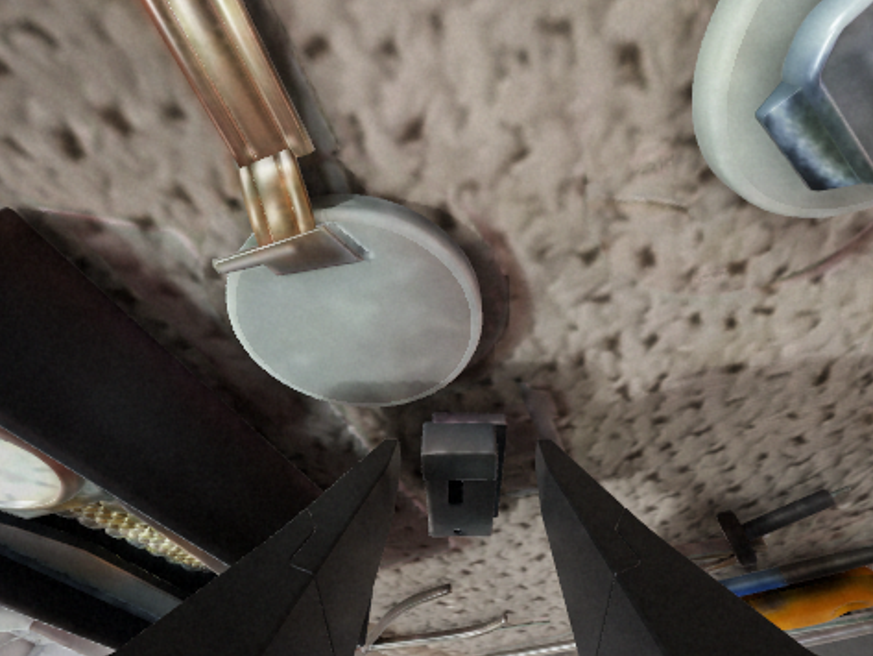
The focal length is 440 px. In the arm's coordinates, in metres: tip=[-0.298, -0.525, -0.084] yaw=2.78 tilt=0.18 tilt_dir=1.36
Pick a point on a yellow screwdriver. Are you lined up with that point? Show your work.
Yellow screwdriver: at (844, 595)
Going straight down, the gripper lands at: (467, 434)
Error right in the picture ~ 0.158 m
Error up in the picture ~ -0.099 m
Picture right, in the arm's axes = (cos(yaw), sin(yaw)) = (cos(2.78), sin(2.78)) = (-0.935, 0.354)
Picture up, in the arm's axes = (-sin(yaw), cos(yaw)) = (-0.354, -0.935)
Move = error right * picture right + error up * picture up = 0.158 * (-0.935, 0.354) + (-0.099) * (-0.354, -0.935) = (-0.113, 0.148) m
Target = tip + move = (-0.298, -0.525) + (-0.113, 0.148) = (-0.411, -0.377) m
Length of the move = sqrt((-0.113)**2 + 0.148**2) = 0.186 m
Lined up (within 0.02 m)? 0.186 >= 0.02, so no
